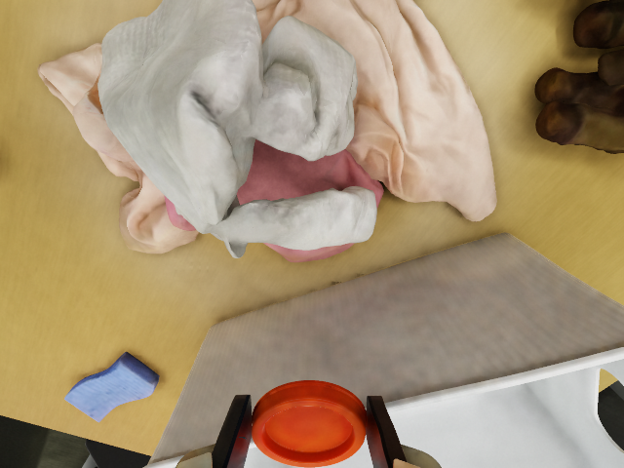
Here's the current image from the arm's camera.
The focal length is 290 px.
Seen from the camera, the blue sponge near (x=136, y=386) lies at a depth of 37.5 centimeters.
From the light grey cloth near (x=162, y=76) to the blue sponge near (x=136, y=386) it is 40.9 centimeters.
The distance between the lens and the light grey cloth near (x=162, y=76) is 11.1 centimeters.
